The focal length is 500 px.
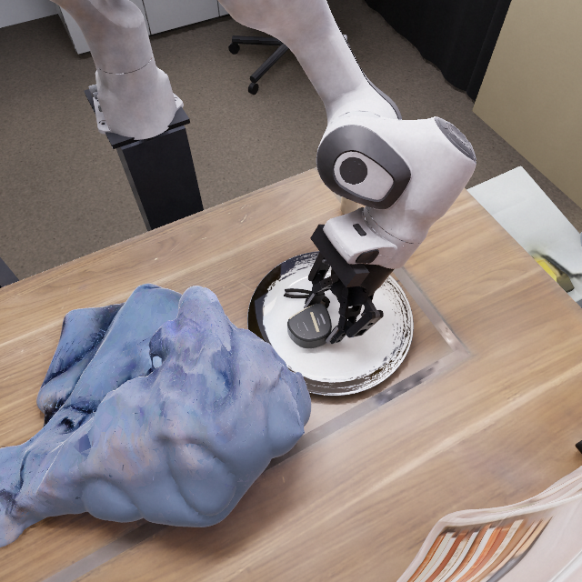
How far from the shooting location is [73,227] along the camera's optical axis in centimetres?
203.7

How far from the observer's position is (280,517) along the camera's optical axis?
64.8 centimetres

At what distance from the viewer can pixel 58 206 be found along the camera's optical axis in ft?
6.884

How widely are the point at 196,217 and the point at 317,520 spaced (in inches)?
21.83

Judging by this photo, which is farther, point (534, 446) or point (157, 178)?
point (157, 178)

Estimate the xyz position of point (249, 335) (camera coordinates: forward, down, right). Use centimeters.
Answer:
(62.1, 5.5, -5.1)

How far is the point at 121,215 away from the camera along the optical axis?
207.3cm

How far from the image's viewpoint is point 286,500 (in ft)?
2.165

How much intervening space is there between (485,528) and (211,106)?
7.717 ft

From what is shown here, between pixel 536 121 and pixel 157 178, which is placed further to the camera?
pixel 536 121

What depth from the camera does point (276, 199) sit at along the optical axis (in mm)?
948

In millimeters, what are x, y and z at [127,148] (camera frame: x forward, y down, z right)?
(1031, -293, -337)

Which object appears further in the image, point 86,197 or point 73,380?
point 86,197

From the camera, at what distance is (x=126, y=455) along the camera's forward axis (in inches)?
22.07

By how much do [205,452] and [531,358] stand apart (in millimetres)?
520

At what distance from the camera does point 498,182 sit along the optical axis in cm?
179.6

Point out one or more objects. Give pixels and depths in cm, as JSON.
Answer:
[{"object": "crumpled blue cloth", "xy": [144, 394], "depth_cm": 58.2}, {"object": "dark grey rounded case", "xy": [312, 323], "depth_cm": 76.6}]

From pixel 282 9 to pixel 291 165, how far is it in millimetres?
1732
